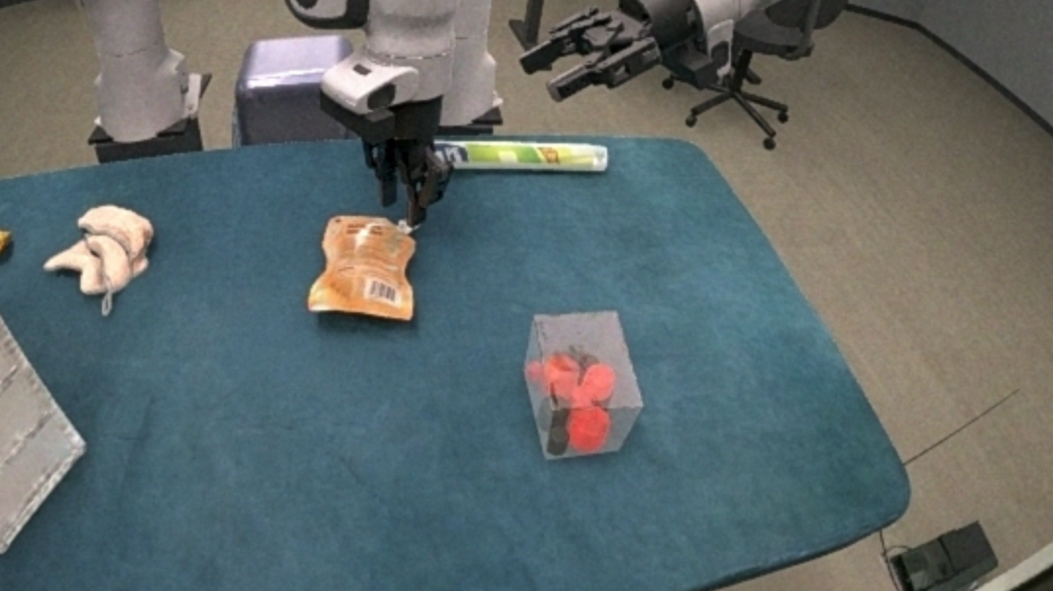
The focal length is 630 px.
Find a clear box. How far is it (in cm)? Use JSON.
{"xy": [590, 401], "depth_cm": 51.7}
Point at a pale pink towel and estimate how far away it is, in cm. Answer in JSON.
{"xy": [109, 246], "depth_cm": 62.5}
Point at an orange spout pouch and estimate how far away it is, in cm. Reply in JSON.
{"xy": [372, 264], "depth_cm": 65.2}
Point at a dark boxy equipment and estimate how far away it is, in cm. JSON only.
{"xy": [967, 546], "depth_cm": 135.1}
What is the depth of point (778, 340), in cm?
71.5
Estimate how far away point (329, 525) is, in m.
0.485
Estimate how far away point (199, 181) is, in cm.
76.3
